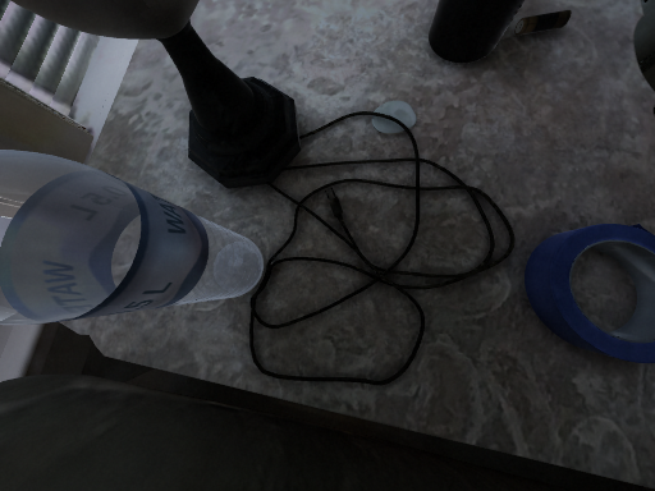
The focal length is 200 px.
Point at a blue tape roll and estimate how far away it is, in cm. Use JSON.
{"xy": [562, 304], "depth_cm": 15.9}
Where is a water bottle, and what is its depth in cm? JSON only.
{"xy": [55, 221], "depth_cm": 6.0}
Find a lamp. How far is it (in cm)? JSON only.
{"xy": [243, 119], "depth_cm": 18.9}
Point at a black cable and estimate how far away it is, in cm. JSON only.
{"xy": [482, 267], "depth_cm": 18.8}
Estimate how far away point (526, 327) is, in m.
0.18
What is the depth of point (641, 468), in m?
0.16
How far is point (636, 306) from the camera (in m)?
0.18
